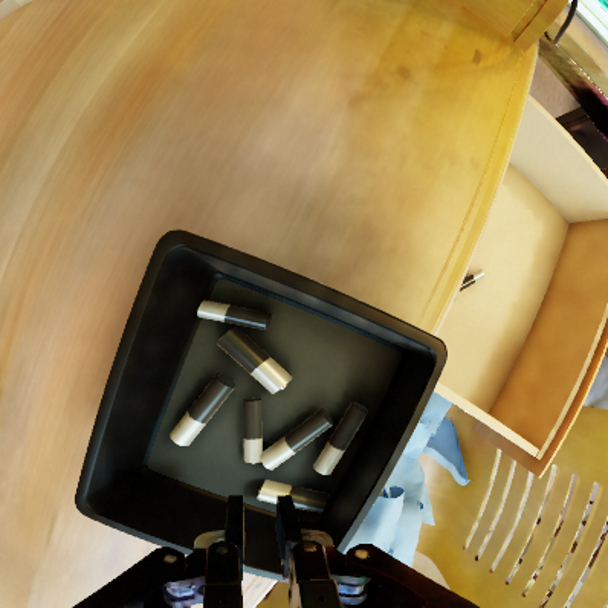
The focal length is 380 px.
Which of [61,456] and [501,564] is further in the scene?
[501,564]

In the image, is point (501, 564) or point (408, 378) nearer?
point (408, 378)

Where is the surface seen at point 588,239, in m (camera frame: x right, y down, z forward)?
(0.390, -0.101, 0.412)

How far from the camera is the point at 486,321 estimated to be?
0.445m

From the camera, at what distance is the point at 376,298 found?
0.243 meters

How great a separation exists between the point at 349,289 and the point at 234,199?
9.1 centimetres

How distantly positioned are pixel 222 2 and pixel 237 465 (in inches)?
13.28

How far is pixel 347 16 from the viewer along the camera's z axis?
9.25 inches

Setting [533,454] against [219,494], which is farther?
[533,454]

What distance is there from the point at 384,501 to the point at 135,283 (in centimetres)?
43.3

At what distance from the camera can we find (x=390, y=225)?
24.3cm

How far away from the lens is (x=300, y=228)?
0.764ft

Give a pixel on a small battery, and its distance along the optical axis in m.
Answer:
(252, 411), 0.220 m

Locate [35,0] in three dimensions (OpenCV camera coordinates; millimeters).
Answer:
(-205, -276, 191)

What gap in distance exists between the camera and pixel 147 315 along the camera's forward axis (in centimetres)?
17.5

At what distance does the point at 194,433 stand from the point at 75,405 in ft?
0.285

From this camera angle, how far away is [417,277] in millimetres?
247

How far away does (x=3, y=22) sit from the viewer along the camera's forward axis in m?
0.186
